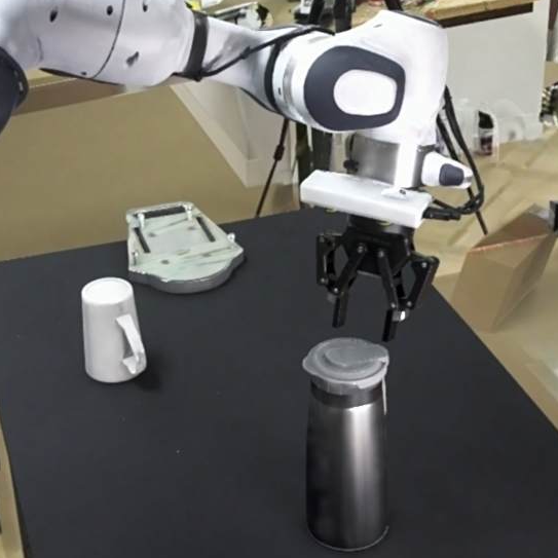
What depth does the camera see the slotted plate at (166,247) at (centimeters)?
206 centimeters.

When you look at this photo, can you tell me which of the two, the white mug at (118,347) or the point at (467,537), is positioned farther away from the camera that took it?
The white mug at (118,347).

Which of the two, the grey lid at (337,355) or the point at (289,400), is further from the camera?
The point at (289,400).

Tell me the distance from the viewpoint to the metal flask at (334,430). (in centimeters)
138 centimeters.

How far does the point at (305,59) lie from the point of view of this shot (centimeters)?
129 centimeters.

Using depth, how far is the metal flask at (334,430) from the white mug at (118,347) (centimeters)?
46 centimeters.

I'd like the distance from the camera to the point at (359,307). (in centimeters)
193 centimeters.

